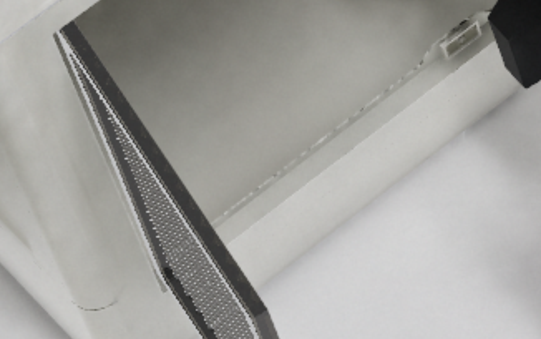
| camera depth of the spot at pixel <508, 240> | 5.9 ft |
| distance from camera to the spot at pixel <375, 299> | 5.9 ft |
| dist the spot at pixel <45, 326> to the spot at pixel <354, 143> | 0.6 ft |
